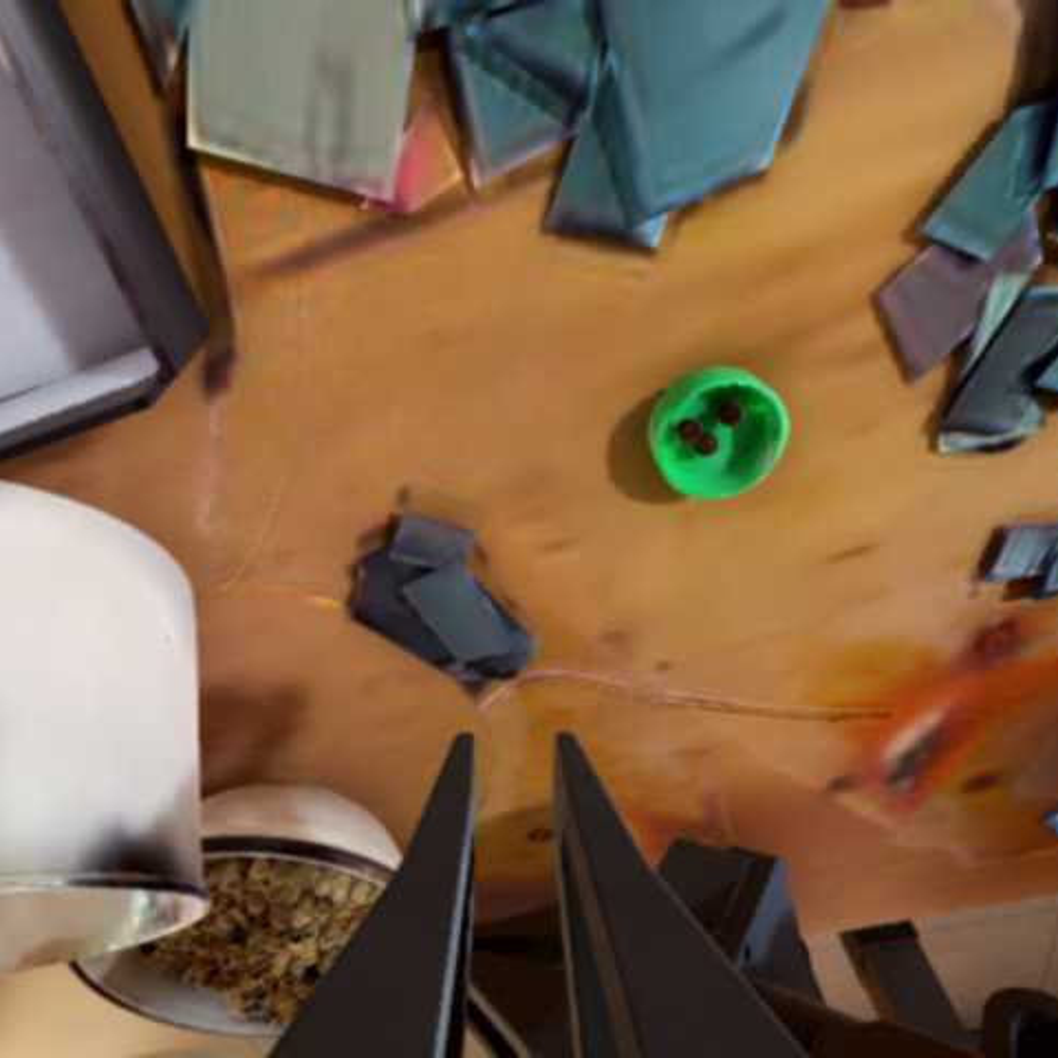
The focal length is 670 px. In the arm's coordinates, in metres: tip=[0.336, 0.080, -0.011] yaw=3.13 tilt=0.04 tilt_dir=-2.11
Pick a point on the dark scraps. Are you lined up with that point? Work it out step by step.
Dark scraps: pixel (459, 627)
Where the gripper would land: (501, 542)
Offset right in the image: about -0.013 m
Offset up in the image: about -0.024 m
Image right, in the arm's axes = (cos(yaw), sin(yaw)) = (cos(3.13), sin(3.13)) = (-1.000, 0.012)
Image up, in the arm's axes = (-sin(yaw), cos(yaw)) = (-0.012, -1.000)
Move = offset right * image right + offset up * image up = -0.013 * (-1.000, 0.012) + (-0.024) * (-0.012, -1.000) = (0.013, 0.024) m
New position = tip + move = (0.336, 0.080) + (0.013, 0.024) = (0.349, 0.104) m
Length of the move = sqrt(0.013^2 + 0.024^2) = 0.027 m
Lined up (within 0.02 m)? 0.027 >= 0.02, so no
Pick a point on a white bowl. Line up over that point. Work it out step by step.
White bowl: pixel (329, 823)
Where the gripper would land: (501, 542)
Offset right in the image: about -0.053 m
Offset up in the image: about -0.084 m
Image right, in the arm's axes = (cos(yaw), sin(yaw)) = (cos(3.13), sin(3.13)) = (-1.000, 0.012)
Image up, in the arm's axes = (-sin(yaw), cos(yaw)) = (-0.012, -1.000)
Move = offset right * image right + offset up * image up = -0.053 * (-1.000, 0.012) + (-0.084) * (-0.012, -1.000) = (0.054, 0.083) m
New position = tip + move = (0.336, 0.080) + (0.054, 0.083) = (0.390, 0.163) m
Length of the move = sqrt(0.054^2 + 0.083^2) = 0.099 m
Lined up before the move (within 0.02 m)? 0.099 >= 0.02, so no
